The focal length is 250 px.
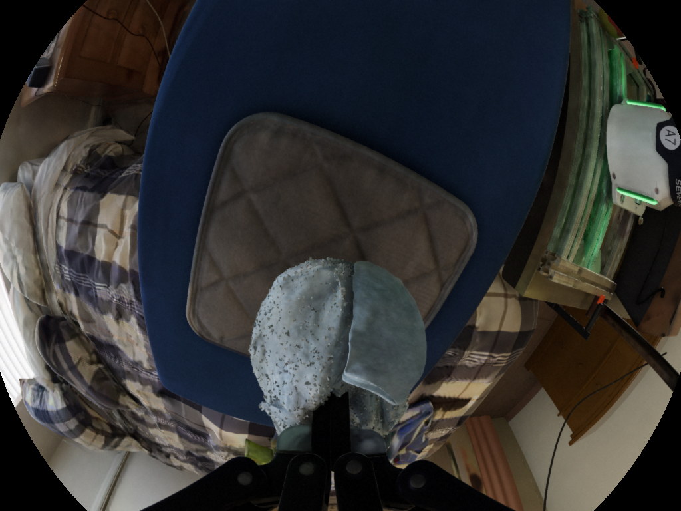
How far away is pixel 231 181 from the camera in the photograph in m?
0.152

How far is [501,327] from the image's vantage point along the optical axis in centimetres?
44.4

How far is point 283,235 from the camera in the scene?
16.9cm

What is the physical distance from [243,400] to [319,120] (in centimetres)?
31.7

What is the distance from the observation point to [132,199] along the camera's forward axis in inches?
15.23

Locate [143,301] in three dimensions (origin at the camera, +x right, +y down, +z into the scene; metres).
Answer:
(-0.208, 0.049, 0.202)

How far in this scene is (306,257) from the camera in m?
0.177

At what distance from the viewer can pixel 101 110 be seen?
0.752 meters

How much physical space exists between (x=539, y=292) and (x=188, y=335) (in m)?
0.501

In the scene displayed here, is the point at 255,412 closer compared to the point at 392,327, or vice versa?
the point at 392,327

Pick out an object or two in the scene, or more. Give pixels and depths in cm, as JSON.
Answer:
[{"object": "plaid pillow", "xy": [104, 384], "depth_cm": 48.9}, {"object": "pale towel", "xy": [370, 331], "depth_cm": 8.2}]

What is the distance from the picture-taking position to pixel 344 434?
6.6 centimetres

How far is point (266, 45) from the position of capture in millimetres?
123

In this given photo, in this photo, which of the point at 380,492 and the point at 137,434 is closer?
the point at 380,492

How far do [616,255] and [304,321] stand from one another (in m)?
0.556

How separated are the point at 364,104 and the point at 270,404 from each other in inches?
6.98

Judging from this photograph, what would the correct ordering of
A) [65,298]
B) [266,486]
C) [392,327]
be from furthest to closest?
[65,298], [392,327], [266,486]

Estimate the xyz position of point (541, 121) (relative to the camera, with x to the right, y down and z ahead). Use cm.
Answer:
(17.9, -12.0, 14.7)
